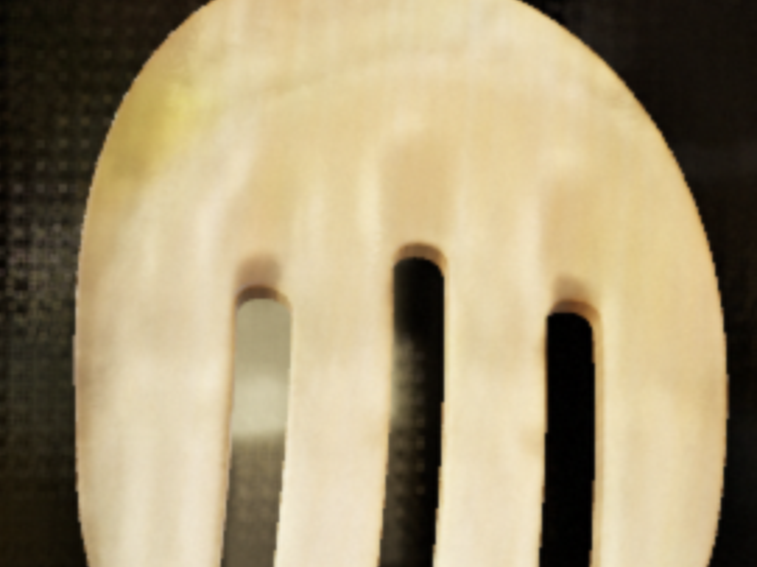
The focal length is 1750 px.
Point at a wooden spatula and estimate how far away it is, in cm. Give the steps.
Location: (398, 124)
Edges: (78, 477), (722, 477)
Size in pixels = 722 - 78 = 644 px
Actual size ≈ 5.9 cm
Distance from the camera = focal length · actual size / size in pixels = 1750 · 5.9 / 644 = 16.0 cm
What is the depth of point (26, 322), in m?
0.180
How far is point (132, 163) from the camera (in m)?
0.165
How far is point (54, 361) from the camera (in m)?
0.179
